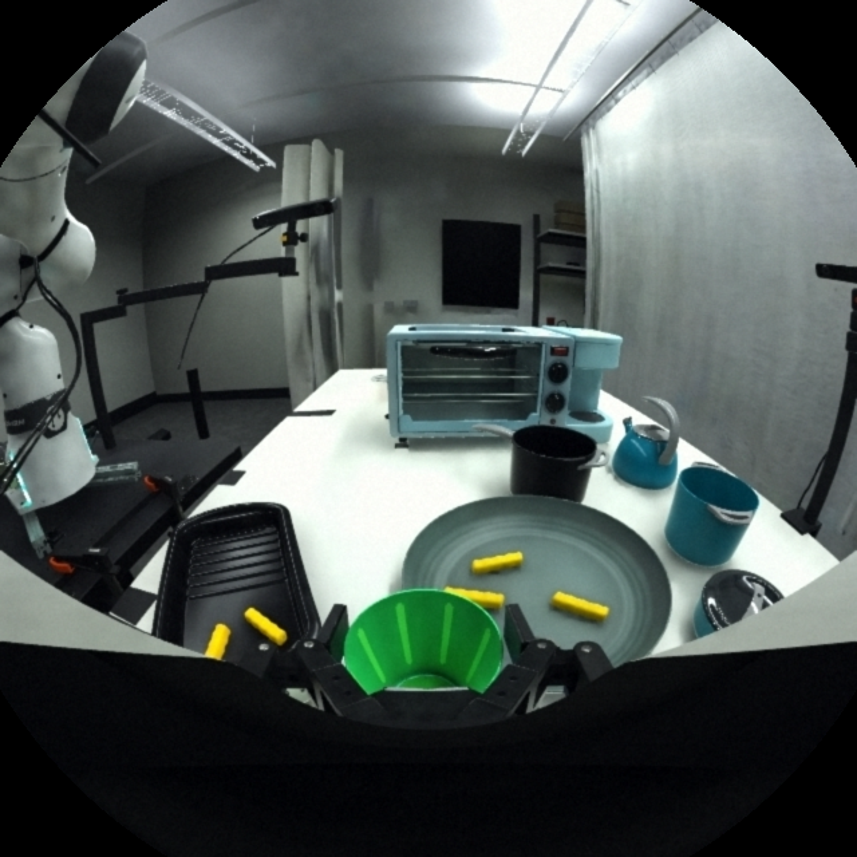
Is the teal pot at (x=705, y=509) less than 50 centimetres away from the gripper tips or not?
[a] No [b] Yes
b
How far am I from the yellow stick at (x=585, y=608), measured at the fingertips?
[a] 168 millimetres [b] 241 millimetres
a
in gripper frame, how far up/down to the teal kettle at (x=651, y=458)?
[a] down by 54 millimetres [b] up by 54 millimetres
b
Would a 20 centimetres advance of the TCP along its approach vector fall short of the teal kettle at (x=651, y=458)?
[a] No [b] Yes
b
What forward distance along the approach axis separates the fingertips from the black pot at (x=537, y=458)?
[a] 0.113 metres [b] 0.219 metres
b
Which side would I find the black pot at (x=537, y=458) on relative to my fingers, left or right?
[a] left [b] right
b
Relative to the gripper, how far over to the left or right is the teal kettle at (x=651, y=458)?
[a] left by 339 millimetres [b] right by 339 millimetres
b
